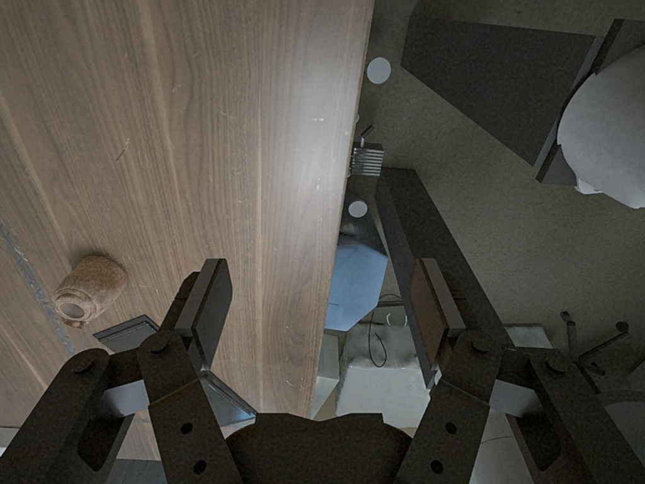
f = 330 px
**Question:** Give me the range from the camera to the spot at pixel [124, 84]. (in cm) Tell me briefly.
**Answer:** The depth of the spot at pixel [124, 84] is 36 cm.

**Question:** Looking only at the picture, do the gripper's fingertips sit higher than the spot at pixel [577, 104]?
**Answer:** No.

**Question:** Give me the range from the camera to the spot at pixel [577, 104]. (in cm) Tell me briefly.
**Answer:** The depth of the spot at pixel [577, 104] is 35 cm.

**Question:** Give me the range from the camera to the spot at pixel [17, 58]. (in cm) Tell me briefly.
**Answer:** The depth of the spot at pixel [17, 58] is 34 cm.

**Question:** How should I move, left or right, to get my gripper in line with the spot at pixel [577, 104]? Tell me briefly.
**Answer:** Measured against the claw, the spot at pixel [577, 104] lies right.

